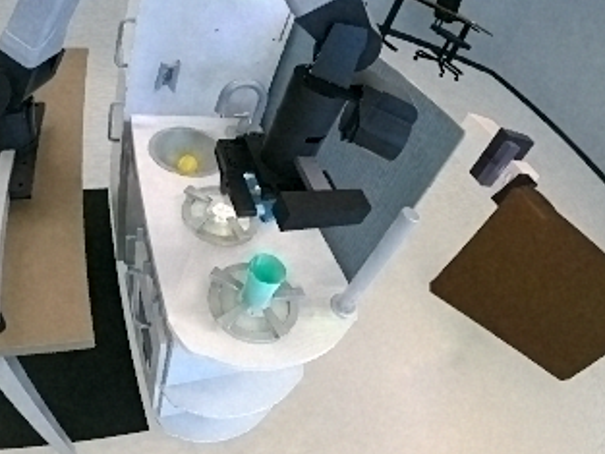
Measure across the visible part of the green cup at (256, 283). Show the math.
Physical size ≈ 7.3 cm
Opposite edges: (243, 301), (276, 258)
Size in the image = √((276 − 243)² + (301 − 258)²) = 54 px
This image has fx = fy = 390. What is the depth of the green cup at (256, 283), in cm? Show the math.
Depth = focal length × physical size / size in the image = 390 × 7.3 / 54 = 52.7 cm
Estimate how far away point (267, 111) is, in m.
0.851
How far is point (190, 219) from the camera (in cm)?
60.2
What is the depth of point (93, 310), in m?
0.956
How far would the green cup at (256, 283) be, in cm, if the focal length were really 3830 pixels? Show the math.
Depth = focal length × physical size / size in the image = 3830 × 7.3 / 54 = 517.8 cm
